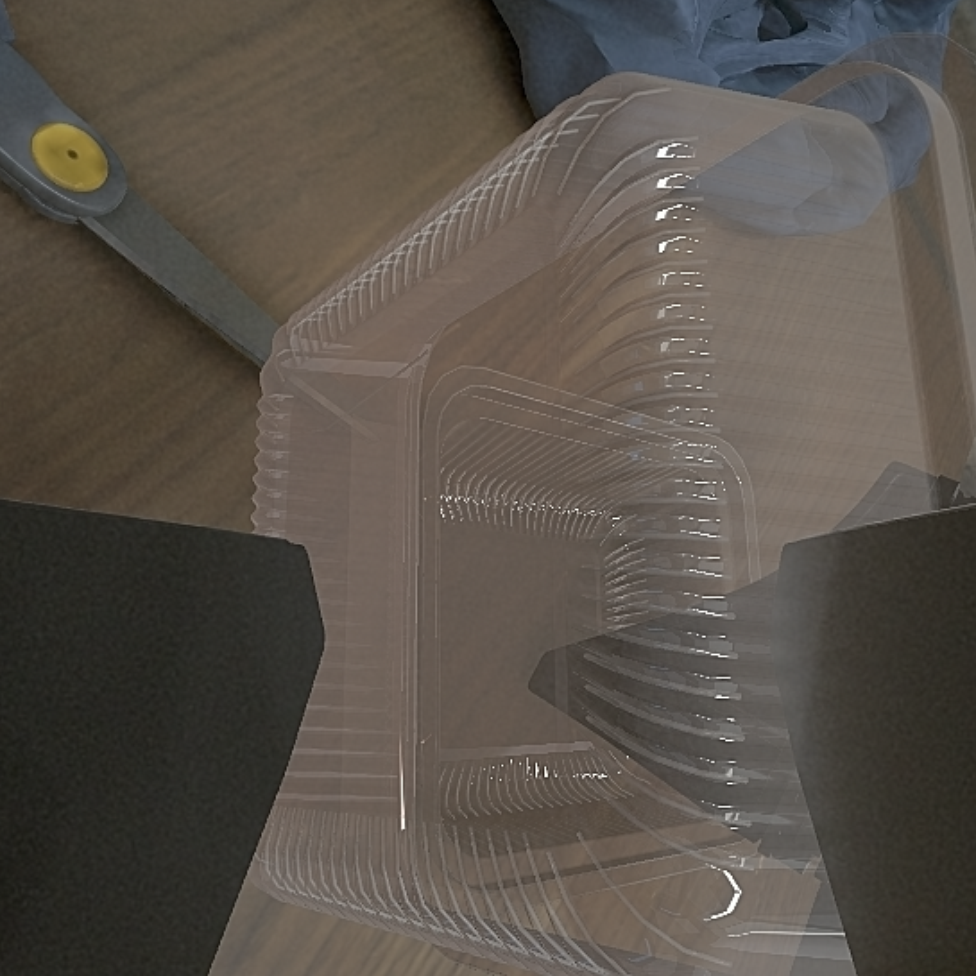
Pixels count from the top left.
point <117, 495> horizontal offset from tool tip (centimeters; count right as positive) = -10.0
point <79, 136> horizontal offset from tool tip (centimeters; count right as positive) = -10.8
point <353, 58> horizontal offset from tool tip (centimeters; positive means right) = -6.7
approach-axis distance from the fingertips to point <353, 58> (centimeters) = 24.3
